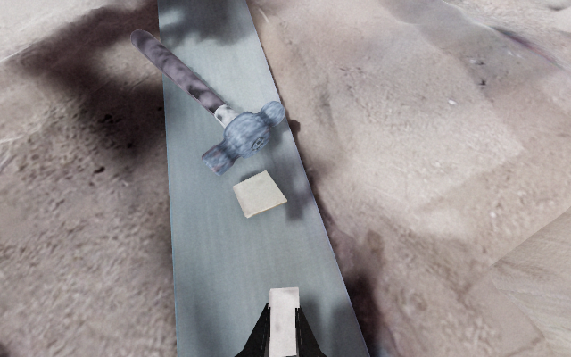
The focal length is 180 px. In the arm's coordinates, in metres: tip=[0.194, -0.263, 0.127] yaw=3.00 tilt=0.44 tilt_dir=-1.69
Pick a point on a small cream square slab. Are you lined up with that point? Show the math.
Small cream square slab: pixel (265, 195)
Going straight down, the gripper lands at: (284, 282)
Offset right in the picture: about -0.018 m
Offset up in the picture: about 0.069 m
Picture right, in the arm's axes = (cos(yaw), sin(yaw)) = (cos(3.00), sin(3.00)) = (-0.990, 0.141)
Picture up, in the arm's axes = (-sin(yaw), cos(yaw)) = (-0.141, -0.990)
Move = offset right * picture right + offset up * picture up = -0.018 * (-0.990, 0.141) + 0.069 * (-0.141, -0.990) = (0.008, -0.071) m
New position = tip + move = (0.194, -0.263) + (0.008, -0.071) = (0.202, -0.334) m
Length of the move = sqrt(0.008^2 + (-0.071)^2) = 0.071 m
Lined up (within 0.02 m)? 0.071 >= 0.02, so no
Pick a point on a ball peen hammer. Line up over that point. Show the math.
Ball peen hammer: pixel (245, 143)
Going straight down, the gripper lands at: (284, 282)
Offset right in the picture: about -0.035 m
Offset up in the picture: about 0.113 m
Picture right, in the arm's axes = (cos(yaw), sin(yaw)) = (cos(3.00), sin(3.00)) = (-0.990, 0.141)
Picture up, in the arm's axes = (-sin(yaw), cos(yaw)) = (-0.141, -0.990)
Move = offset right * picture right + offset up * picture up = -0.035 * (-0.990, 0.141) + 0.113 * (-0.141, -0.990) = (0.019, -0.117) m
New position = tip + move = (0.194, -0.263) + (0.019, -0.117) = (0.213, -0.380) m
Length of the move = sqrt(0.019^2 + (-0.117)^2) = 0.119 m
Lined up before the move (within 0.02 m)? 0.119 >= 0.02, so no
